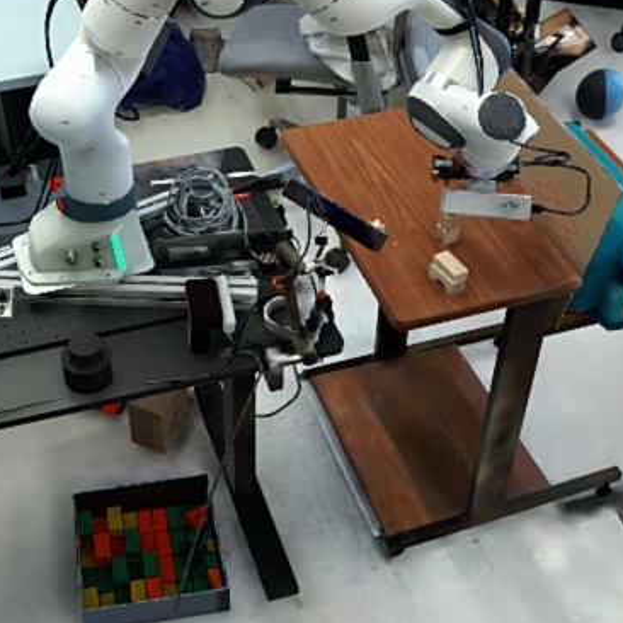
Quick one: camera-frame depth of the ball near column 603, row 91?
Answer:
Looking through the camera, the ball near column 603, row 91 is about 11.6 ft away.
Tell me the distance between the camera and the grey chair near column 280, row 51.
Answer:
Along the camera's viewing axis, the grey chair near column 280, row 51 is 9.2 ft out.
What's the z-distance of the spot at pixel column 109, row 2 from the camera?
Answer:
The depth of the spot at pixel column 109, row 2 is 4.9 ft.
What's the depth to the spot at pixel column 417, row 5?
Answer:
The photo places the spot at pixel column 417, row 5 at a depth of 5.1 ft.
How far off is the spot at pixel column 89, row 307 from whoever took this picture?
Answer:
The spot at pixel column 89, row 307 is at a depth of 6.0 ft.
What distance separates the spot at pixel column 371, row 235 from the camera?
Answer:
The distance from the camera to the spot at pixel column 371, row 235 is 5.2 ft.
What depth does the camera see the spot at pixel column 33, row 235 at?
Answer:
Looking through the camera, the spot at pixel column 33, row 235 is about 5.9 ft away.
